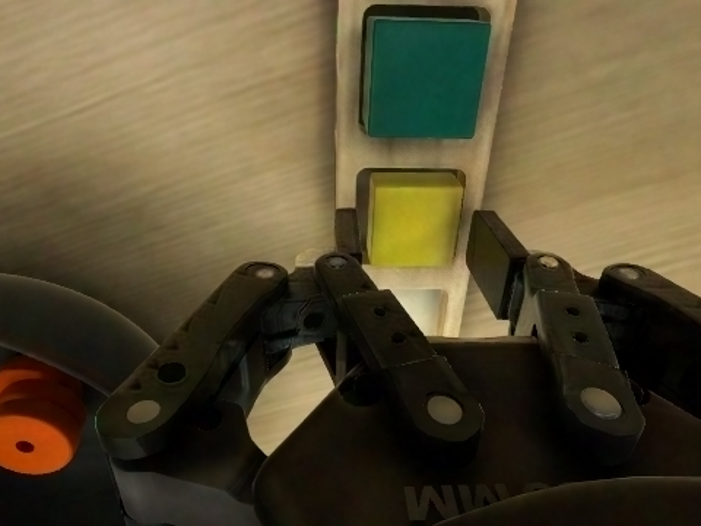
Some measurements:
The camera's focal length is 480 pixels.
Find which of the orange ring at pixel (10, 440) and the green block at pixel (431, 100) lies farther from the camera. the orange ring
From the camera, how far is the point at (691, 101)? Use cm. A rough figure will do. 18 centimetres
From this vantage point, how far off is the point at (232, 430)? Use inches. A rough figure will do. 3 inches
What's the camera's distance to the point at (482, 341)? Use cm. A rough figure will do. 10 centimetres
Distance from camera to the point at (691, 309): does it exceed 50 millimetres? yes
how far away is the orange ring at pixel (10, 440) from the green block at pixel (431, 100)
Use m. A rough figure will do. 0.21 metres
